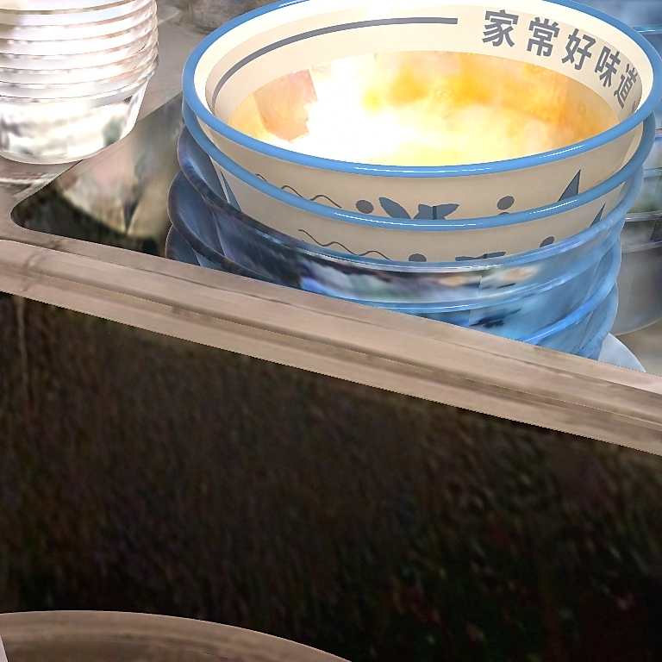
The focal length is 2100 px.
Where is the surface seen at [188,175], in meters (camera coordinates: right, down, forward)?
(-0.060, -0.065, 0.882)

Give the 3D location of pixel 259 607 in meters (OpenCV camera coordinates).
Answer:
(-0.028, 0.109, 0.831)

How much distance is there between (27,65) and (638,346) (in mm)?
430

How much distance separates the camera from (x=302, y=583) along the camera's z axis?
0.813 meters

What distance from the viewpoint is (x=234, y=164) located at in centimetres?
84.3

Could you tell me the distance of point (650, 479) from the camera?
71.1 centimetres

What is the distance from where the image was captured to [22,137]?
2.949 ft

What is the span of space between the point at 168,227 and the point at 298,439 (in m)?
0.246

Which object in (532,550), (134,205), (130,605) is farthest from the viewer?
(134,205)

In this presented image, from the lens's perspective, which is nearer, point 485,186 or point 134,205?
point 485,186

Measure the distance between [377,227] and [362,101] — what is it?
0.569ft

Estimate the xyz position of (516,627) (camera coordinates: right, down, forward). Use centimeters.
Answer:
(6.8, 10.9, 77.0)

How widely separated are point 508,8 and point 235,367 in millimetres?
273

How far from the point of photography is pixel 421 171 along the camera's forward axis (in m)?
0.801

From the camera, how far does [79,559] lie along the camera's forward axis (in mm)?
869

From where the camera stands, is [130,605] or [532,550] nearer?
[532,550]

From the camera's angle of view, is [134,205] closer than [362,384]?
No

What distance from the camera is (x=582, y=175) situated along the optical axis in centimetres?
83.8

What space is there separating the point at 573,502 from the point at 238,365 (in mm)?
136

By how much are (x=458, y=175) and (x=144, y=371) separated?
0.141 m

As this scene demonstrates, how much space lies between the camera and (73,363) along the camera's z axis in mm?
818

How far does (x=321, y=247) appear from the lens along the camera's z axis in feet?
2.730

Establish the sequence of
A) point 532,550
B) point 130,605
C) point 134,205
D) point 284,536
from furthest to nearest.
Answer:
point 134,205 → point 130,605 → point 284,536 → point 532,550
